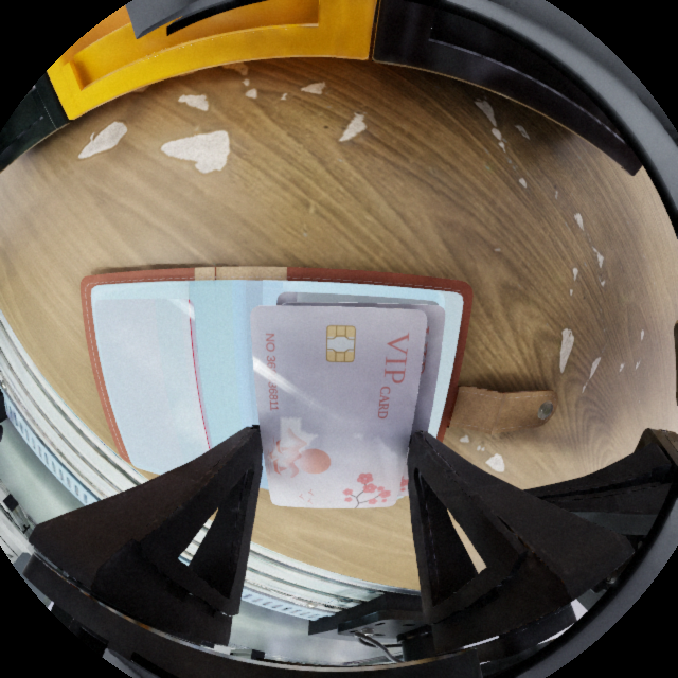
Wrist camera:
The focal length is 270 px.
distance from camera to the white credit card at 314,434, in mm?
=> 91 millimeters or so.
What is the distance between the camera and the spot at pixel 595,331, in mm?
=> I'd say 101 millimeters.
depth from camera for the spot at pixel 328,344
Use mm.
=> The spot at pixel 328,344 sits about 83 millimeters away.
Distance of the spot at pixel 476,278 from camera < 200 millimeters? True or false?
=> true
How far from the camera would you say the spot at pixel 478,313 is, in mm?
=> Roughly 98 millimeters.
